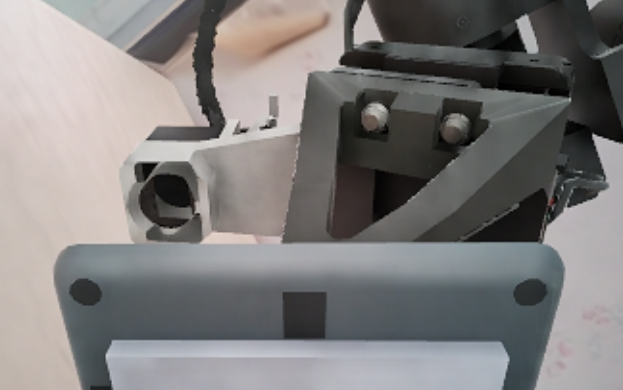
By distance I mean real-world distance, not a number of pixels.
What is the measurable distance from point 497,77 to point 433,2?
8.3 cm

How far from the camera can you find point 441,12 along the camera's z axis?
0.726 ft

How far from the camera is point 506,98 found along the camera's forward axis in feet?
0.459

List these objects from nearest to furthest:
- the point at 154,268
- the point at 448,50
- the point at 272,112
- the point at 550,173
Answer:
the point at 154,268
the point at 550,173
the point at 448,50
the point at 272,112

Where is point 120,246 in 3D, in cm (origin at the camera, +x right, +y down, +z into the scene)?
(-3.0, 0.8, 8.7)

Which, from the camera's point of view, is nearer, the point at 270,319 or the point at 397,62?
the point at 270,319

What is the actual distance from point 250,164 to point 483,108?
8.9cm

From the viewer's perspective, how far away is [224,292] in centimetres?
8.6

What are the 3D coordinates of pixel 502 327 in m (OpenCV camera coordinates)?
(0.030, 0.021, 0.090)

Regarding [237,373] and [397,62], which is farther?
[397,62]

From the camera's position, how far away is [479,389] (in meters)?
0.091

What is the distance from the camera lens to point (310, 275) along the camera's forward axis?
85mm

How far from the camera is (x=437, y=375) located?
89mm

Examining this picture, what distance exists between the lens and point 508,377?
3.74 inches

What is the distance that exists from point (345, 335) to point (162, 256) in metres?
0.032

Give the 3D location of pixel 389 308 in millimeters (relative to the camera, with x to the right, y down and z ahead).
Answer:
(12, 18, 88)

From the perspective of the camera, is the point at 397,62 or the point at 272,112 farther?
the point at 272,112

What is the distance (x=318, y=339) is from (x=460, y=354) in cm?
2.3

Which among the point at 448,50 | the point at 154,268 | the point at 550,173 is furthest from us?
the point at 448,50

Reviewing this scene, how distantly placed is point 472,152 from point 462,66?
0.114ft

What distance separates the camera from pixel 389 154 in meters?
0.149

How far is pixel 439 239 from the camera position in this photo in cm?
11.6
